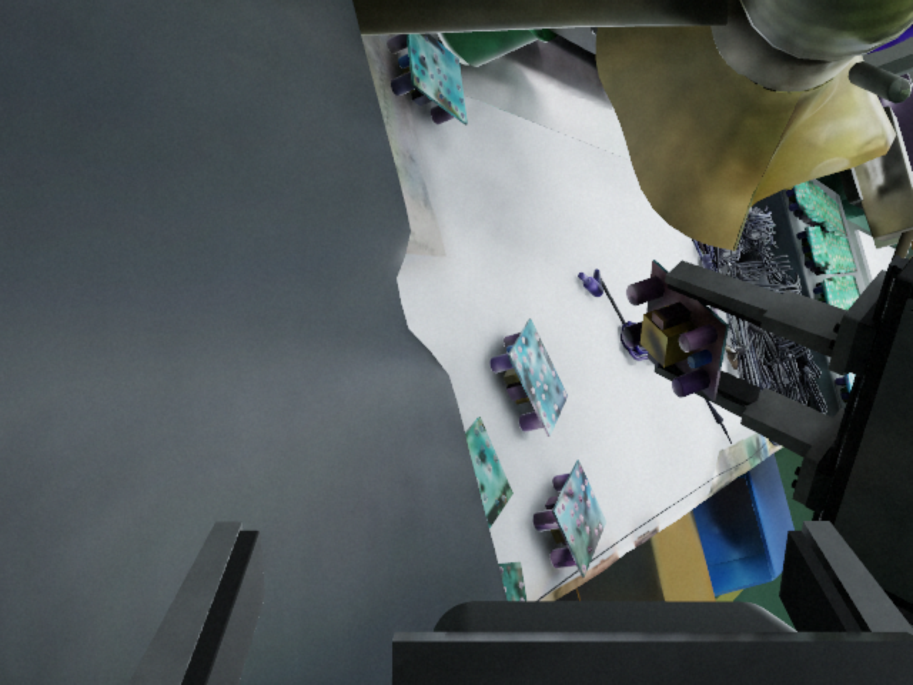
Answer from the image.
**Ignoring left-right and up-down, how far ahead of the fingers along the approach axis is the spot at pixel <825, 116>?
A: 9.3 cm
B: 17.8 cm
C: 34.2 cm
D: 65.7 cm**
C

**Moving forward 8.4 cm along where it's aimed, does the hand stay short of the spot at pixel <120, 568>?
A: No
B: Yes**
A

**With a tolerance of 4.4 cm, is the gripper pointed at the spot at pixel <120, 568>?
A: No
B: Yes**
A

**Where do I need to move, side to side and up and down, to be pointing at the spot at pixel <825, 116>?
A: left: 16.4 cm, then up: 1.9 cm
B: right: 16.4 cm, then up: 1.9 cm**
B

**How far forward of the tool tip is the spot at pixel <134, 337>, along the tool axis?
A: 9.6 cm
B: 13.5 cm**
A

